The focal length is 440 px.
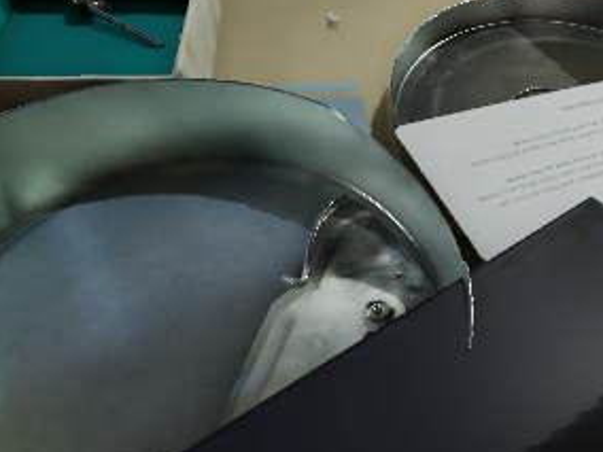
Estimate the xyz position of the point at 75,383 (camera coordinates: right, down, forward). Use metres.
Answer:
(-0.047, 0.038, 0.114)

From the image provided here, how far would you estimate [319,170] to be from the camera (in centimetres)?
14.3

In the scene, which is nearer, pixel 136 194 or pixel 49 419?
pixel 49 419

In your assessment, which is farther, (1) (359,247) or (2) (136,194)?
(2) (136,194)

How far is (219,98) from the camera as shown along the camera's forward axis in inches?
5.48

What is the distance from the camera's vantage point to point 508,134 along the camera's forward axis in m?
0.127

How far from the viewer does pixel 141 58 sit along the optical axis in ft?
0.625

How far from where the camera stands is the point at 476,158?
0.122 metres

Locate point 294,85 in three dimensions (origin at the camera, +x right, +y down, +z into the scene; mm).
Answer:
(3, -45, 173)

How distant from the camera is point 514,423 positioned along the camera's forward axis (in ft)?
0.201

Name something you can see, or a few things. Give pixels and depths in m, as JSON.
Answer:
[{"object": "white card", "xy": [474, 175], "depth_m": 0.117}]

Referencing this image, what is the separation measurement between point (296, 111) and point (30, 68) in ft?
0.337

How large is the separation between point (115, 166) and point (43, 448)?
7.9 cm

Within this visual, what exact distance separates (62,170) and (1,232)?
2.2 centimetres

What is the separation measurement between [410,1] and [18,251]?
167 mm

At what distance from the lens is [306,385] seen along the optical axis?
0.250ft

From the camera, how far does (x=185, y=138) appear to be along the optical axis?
5.94 inches
